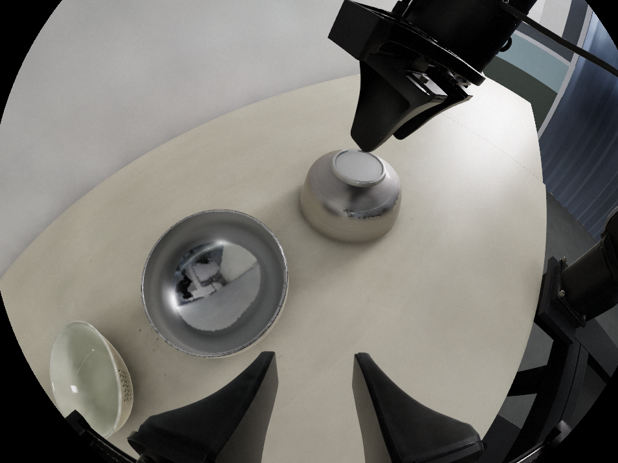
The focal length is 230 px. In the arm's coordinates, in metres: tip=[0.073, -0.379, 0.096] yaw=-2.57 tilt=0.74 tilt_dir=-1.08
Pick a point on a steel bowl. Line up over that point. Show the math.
Steel bowl: pixel (203, 288)
Where the gripper would land: (310, 368)
Gap right in the picture: about -0.115 m
Gap up in the picture: about 0.071 m
Picture right, in the arm's axes = (cos(yaw), sin(yaw)) = (cos(-2.57), sin(-2.57)) = (-0.841, -0.541)
Picture up, in the arm's axes = (-sin(yaw), cos(yaw)) = (0.541, -0.841)
Move = gap right * picture right + gap up * picture up = -0.115 * (-0.841, -0.541) + 0.071 * (0.541, -0.841) = (0.135, 0.003) m
Target = tip + move = (0.073, -0.379) + (0.135, 0.003) = (0.208, -0.376) m
Length of the move = sqrt(0.135^2 + 0.003^2) = 0.135 m
Already lined up (within 0.02 m)? 0.135 >= 0.02, so no
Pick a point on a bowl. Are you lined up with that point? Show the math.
Bowl: pixel (118, 368)
Where the gripper would land: (310, 368)
Gap right in the picture: about -0.174 m
Gap up in the picture: about -0.040 m
Picture right, in the arm's axes = (cos(yaw), sin(yaw)) = (cos(-2.57), sin(-2.57)) = (-0.841, -0.541)
Picture up, in the arm's axes = (-sin(yaw), cos(yaw)) = (0.541, -0.841)
Move = gap right * picture right + gap up * picture up = -0.174 * (-0.841, -0.541) + (-0.040) * (0.541, -0.841) = (0.125, 0.128) m
Target = tip + move = (0.073, -0.379) + (0.125, 0.128) = (0.198, -0.251) m
Length of the move = sqrt(0.125^2 + 0.128^2) = 0.179 m
Lined up (within 0.02 m)? 0.179 >= 0.02, so no
